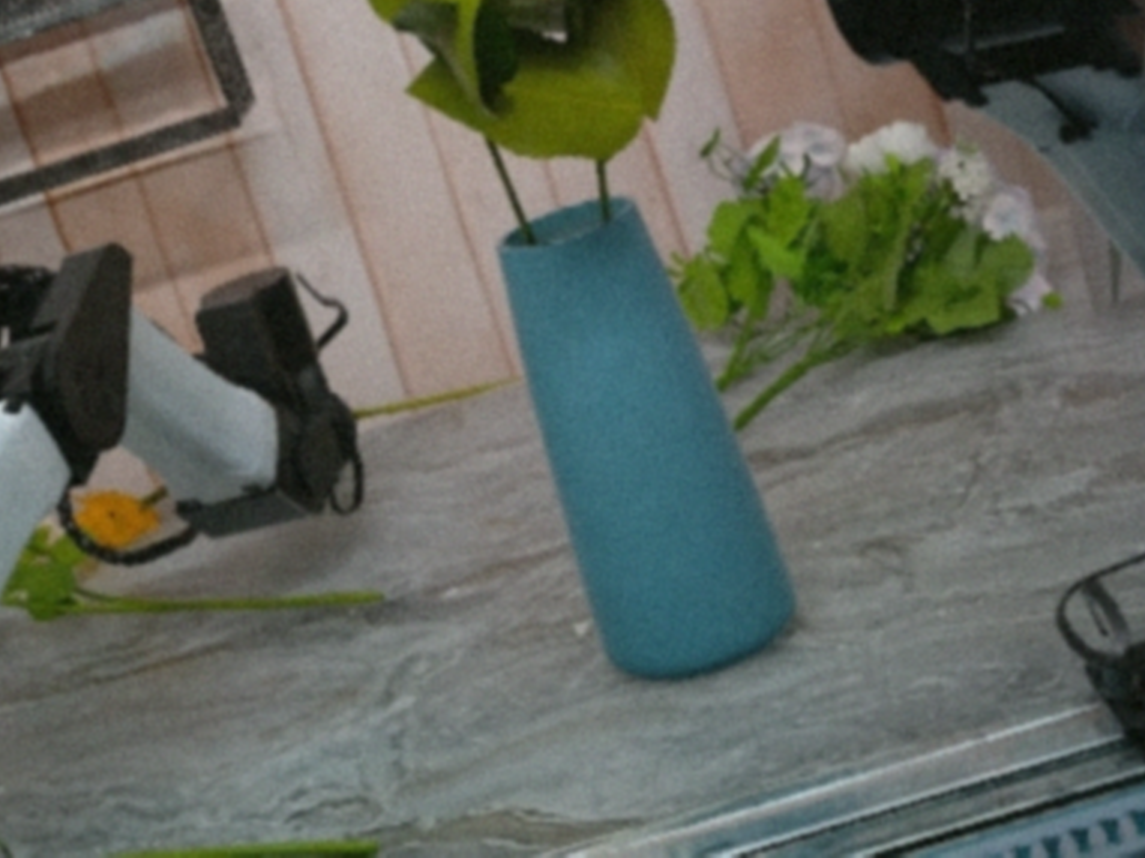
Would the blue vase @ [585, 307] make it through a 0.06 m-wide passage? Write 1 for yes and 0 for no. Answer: 0
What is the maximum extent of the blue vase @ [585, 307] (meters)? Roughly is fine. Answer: 0.2 m
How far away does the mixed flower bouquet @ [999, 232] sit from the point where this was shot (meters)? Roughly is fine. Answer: 1.4 m
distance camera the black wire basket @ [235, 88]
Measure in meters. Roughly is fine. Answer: 1.6 m
